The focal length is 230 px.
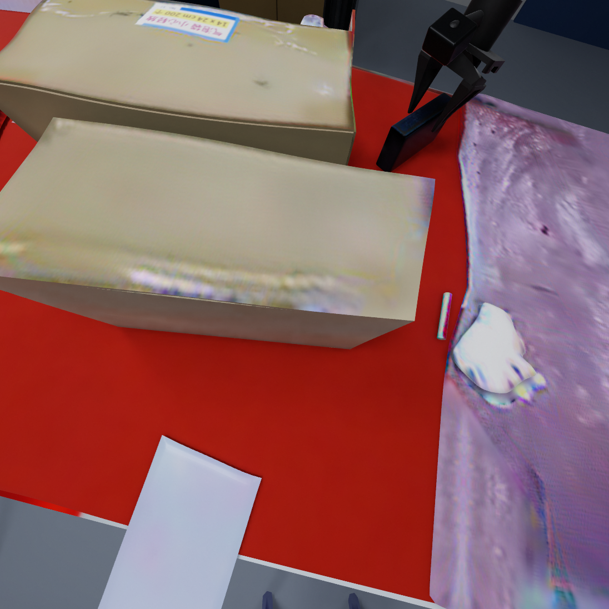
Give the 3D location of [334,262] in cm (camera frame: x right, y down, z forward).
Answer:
(2.3, -3.1, 17.1)

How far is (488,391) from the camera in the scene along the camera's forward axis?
12.40 inches

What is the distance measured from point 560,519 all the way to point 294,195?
19.29 inches

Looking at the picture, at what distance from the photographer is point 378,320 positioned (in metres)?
0.166

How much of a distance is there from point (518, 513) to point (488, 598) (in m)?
0.095

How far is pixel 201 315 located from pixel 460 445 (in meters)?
0.353

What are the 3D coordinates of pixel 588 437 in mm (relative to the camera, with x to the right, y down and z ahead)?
(394, 185, 305)

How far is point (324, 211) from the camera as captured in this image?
7.38 inches

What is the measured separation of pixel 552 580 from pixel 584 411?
212 millimetres

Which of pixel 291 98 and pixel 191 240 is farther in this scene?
pixel 291 98

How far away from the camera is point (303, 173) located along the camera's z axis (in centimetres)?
19.9

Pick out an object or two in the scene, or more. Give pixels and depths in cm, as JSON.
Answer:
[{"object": "white glove", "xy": [493, 356], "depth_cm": 31.7}, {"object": "closed tan cardboard box", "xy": [156, 225], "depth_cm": 17.4}]

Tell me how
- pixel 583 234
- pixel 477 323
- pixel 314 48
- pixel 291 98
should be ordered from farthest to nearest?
pixel 583 234 > pixel 477 323 > pixel 314 48 > pixel 291 98

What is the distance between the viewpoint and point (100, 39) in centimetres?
23.0

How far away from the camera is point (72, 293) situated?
172 mm

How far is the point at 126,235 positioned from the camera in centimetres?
16.9

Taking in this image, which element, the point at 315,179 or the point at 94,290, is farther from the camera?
the point at 315,179

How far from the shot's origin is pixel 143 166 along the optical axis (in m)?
0.189
